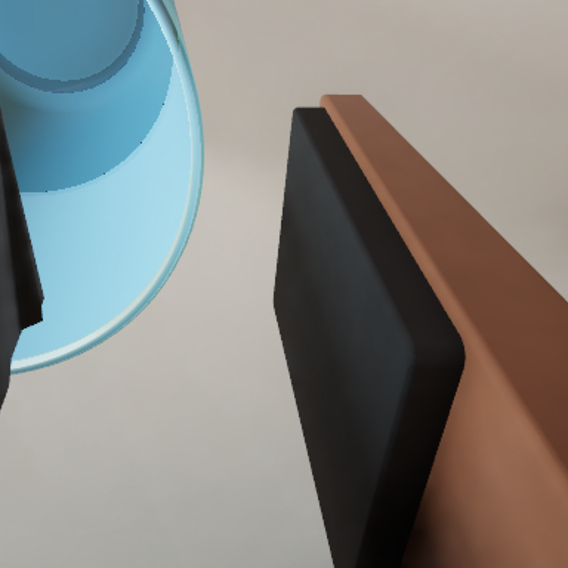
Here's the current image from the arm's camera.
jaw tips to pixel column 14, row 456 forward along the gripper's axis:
98 millimetres
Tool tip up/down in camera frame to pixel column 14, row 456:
down
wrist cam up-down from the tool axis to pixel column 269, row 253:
down by 68 millimetres
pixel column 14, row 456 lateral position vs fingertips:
left by 59 millimetres
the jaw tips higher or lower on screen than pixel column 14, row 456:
higher
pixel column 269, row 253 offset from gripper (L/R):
right by 30 millimetres
